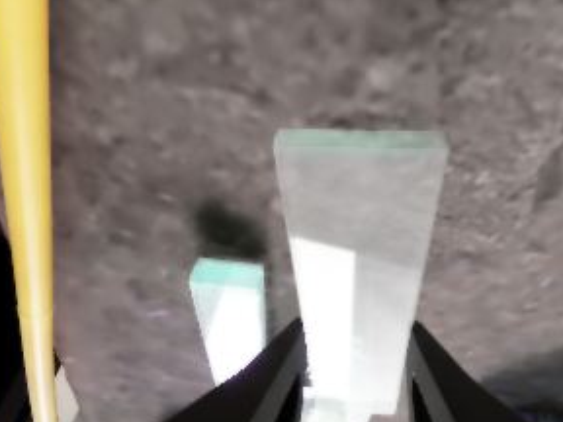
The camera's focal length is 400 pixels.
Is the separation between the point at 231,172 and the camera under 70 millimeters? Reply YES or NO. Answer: NO
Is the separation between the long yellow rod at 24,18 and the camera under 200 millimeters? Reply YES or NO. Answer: YES
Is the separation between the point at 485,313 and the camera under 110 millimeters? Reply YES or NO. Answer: NO
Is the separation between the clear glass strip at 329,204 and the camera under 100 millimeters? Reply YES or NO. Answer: YES
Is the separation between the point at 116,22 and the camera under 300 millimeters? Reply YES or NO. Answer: YES
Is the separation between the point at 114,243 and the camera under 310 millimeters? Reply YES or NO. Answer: YES
